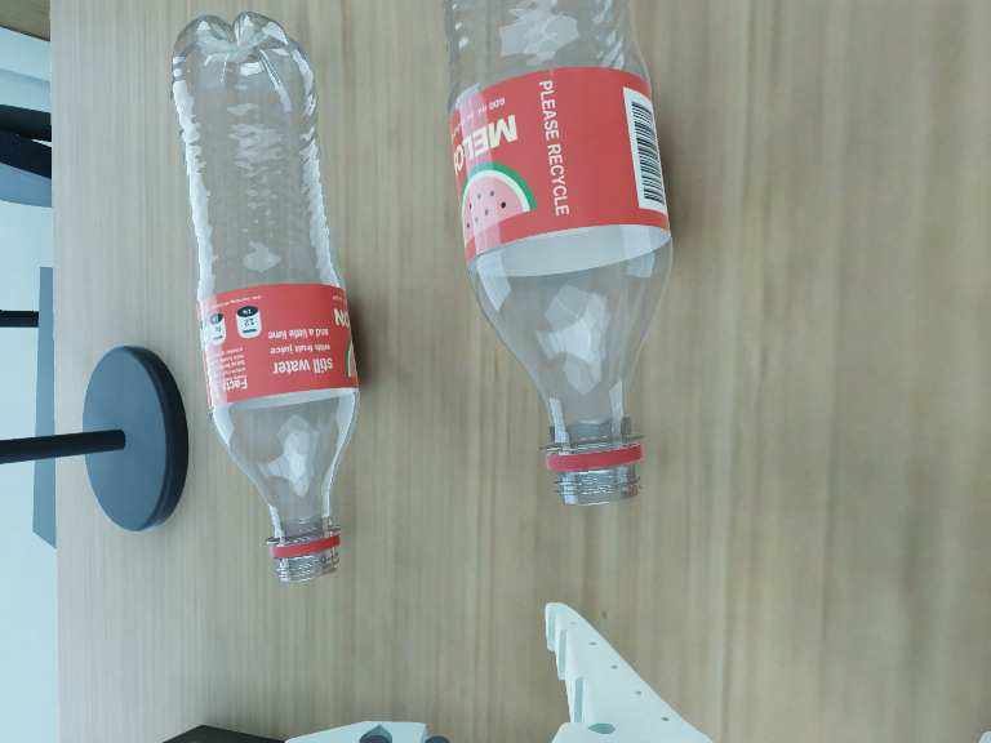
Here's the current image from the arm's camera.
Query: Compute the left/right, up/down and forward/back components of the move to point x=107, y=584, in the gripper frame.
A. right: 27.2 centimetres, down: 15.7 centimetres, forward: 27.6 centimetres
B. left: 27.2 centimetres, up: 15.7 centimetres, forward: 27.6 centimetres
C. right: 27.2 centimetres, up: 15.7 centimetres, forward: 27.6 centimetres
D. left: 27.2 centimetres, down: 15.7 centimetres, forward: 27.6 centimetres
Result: D. left: 27.2 centimetres, down: 15.7 centimetres, forward: 27.6 centimetres
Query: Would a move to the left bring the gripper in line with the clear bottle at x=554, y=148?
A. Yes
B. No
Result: B. No
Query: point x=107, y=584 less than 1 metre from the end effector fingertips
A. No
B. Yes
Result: B. Yes
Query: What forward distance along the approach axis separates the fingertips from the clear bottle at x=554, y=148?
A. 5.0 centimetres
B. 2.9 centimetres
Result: B. 2.9 centimetres
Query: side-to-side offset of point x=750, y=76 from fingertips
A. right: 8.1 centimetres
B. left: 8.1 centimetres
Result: A. right: 8.1 centimetres
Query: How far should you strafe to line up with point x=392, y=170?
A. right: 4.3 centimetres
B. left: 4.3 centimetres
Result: B. left: 4.3 centimetres
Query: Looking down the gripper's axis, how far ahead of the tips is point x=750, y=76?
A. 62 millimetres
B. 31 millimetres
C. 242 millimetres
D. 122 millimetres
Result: A. 62 millimetres
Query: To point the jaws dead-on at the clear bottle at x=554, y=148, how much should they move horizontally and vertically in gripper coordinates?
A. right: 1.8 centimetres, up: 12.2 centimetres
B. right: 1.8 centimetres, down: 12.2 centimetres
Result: A. right: 1.8 centimetres, up: 12.2 centimetres
